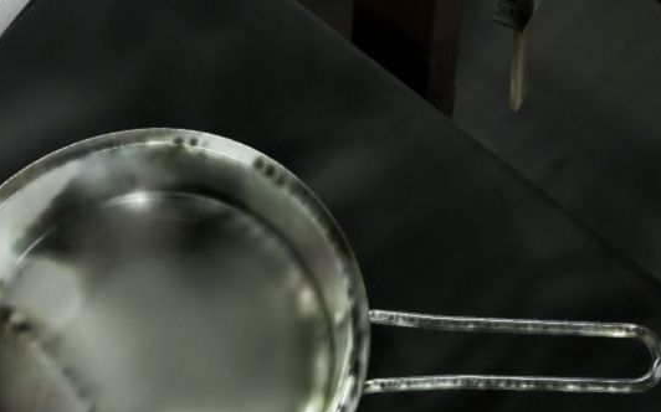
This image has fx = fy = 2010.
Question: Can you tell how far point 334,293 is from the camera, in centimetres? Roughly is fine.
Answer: 57

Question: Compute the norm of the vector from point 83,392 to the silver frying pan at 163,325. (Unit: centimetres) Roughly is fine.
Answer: 3

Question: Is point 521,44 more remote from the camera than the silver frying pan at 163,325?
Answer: Yes.

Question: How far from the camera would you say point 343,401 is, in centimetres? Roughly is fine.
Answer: 54

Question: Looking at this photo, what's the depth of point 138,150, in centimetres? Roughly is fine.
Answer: 57

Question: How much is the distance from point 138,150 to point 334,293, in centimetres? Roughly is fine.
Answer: 7

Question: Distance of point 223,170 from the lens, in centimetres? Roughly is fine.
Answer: 58

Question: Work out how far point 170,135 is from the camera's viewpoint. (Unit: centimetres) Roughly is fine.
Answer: 57

